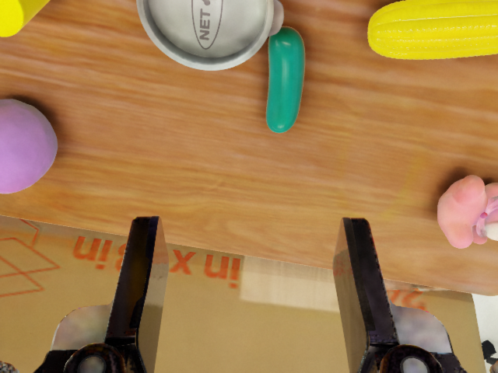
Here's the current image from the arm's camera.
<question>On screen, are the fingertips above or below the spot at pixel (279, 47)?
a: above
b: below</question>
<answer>b</answer>
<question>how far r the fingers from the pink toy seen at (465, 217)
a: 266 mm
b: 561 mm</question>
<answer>a</answer>
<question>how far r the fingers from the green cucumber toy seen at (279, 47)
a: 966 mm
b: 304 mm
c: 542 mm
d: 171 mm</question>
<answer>d</answer>
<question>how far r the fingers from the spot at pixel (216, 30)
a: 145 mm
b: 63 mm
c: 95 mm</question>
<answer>a</answer>
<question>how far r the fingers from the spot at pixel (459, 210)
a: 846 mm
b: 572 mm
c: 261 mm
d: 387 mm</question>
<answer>c</answer>
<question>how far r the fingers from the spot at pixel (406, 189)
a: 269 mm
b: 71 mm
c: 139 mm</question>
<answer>a</answer>
